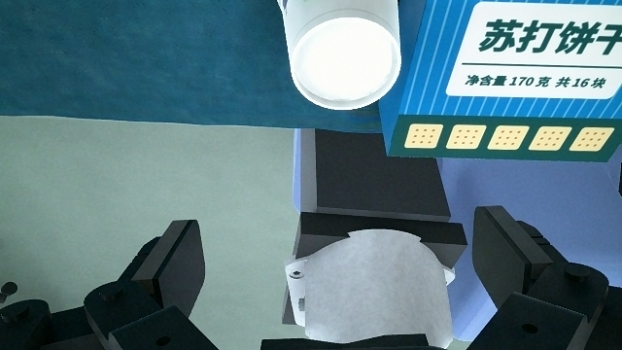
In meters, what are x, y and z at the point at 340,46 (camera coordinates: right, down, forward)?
(0.014, -0.061, 0.223)

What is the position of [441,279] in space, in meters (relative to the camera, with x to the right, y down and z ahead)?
(0.135, 0.108, 0.488)

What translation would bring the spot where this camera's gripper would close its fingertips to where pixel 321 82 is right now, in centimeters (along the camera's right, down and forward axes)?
(-0.3, -6.5, 8.3)

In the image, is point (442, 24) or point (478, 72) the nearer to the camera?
point (442, 24)

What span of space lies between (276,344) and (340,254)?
0.378m

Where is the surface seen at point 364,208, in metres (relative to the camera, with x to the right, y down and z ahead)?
(0.055, 0.034, 0.479)

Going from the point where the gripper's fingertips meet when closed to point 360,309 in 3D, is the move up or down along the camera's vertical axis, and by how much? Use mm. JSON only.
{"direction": "down", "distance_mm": 103}

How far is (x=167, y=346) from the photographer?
0.079 m

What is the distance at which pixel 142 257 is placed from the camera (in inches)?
5.16

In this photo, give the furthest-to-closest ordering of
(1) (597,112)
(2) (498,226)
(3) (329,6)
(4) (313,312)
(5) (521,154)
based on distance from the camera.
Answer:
(4) (313,312) > (5) (521,154) > (1) (597,112) > (3) (329,6) > (2) (498,226)

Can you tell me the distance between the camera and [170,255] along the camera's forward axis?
0.123 m

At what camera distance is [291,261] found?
49.5 cm

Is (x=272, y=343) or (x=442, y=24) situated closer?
(x=272, y=343)

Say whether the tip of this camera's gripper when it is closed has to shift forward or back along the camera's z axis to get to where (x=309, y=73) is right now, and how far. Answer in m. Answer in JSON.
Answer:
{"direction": "forward", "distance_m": 0.079}

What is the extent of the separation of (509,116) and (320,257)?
0.240m

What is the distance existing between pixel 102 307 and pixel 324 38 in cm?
15.8

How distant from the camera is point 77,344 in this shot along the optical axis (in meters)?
0.100

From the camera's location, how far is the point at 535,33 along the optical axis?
26.2 centimetres

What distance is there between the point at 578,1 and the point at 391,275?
275 mm

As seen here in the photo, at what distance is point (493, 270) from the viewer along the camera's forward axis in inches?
5.13

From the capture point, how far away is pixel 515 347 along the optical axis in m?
0.074

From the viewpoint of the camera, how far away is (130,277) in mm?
121

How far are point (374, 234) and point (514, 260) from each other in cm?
34.8

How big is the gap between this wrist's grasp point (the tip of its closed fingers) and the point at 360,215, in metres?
0.332

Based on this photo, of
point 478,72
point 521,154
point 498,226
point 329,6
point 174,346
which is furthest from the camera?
point 521,154

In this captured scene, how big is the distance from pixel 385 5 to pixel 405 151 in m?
0.129

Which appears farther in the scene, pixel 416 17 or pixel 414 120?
pixel 414 120
